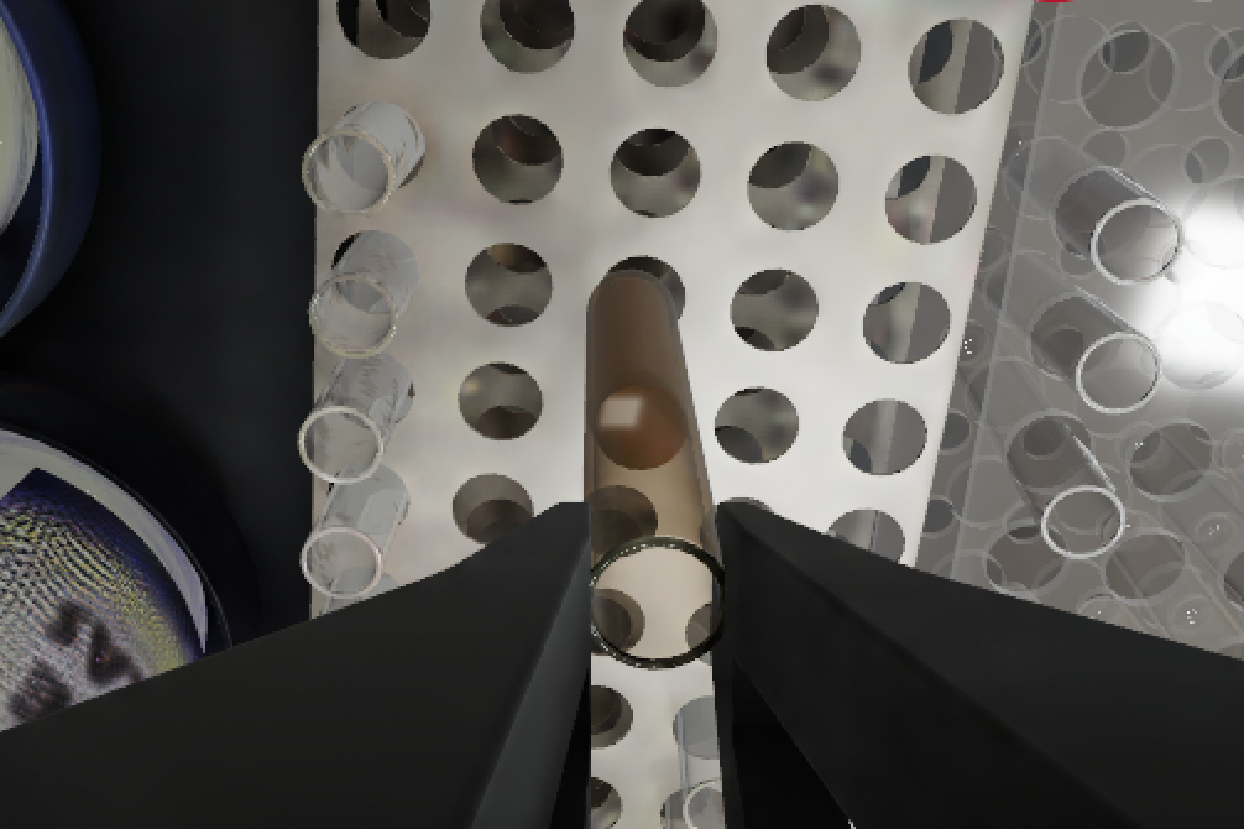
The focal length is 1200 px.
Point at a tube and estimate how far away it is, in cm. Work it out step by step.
Position in the image: (345, 545)
Edges: (319, 512), (390, 548)
Size in pixels = √((390 - 319)² + (548 - 512)²) = 80 px
True size ≈ 1.2 cm
Depth = focal length × true size / size in pixels = 1200 × 1.2 / 80 = 18.0 cm
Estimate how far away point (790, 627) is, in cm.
6.6
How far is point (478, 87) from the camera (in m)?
0.16
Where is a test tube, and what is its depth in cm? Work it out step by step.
Position in the image: (626, 399)
Edges: (584, 473), (706, 466)
Size in pixels = √((706 - 584)² + (473 - 466)²) = 122 px
True size ≈ 1.1 cm
Depth = focal length × true size / size in pixels = 1200 × 1.1 / 122 = 10.8 cm
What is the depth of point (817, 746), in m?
0.06
